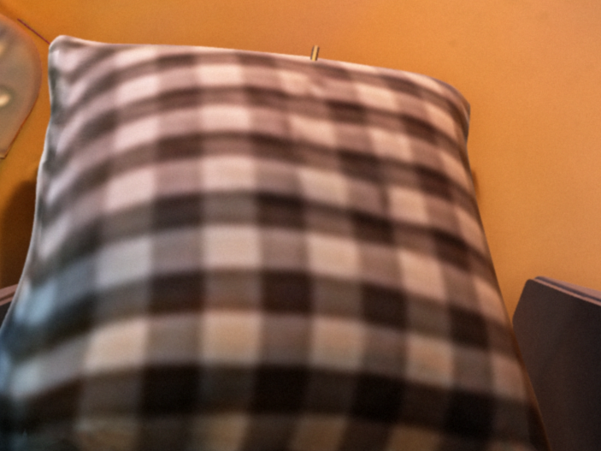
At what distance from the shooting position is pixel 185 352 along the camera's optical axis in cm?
8.5

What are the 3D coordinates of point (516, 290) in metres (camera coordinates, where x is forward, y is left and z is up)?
(0.141, -0.040, -0.012)

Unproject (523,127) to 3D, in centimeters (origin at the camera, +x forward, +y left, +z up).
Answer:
(16.7, -4.8, 2.1)

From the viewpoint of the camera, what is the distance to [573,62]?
7.08 inches

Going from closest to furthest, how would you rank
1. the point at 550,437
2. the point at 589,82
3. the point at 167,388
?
the point at 167,388 < the point at 550,437 < the point at 589,82

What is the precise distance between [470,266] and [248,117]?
1.48 inches

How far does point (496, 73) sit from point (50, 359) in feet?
0.421

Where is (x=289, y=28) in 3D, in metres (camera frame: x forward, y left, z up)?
(0.184, 0.003, 0.048)

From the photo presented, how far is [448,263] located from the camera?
0.105 meters

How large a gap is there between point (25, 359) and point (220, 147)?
0.037 meters

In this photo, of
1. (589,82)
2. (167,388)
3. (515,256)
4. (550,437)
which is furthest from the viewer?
(589,82)

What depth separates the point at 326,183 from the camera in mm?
102

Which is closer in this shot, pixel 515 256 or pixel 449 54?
pixel 515 256

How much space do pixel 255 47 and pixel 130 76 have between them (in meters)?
0.067

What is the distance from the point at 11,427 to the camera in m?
0.082

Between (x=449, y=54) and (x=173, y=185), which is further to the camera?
(x=449, y=54)

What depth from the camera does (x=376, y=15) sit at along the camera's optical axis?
0.188 m

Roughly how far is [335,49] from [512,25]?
45mm

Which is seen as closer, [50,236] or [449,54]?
[50,236]

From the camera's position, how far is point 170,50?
0.403 ft

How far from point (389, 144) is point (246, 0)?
92 mm

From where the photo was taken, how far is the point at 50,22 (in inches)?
7.20

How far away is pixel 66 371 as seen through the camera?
0.083 m
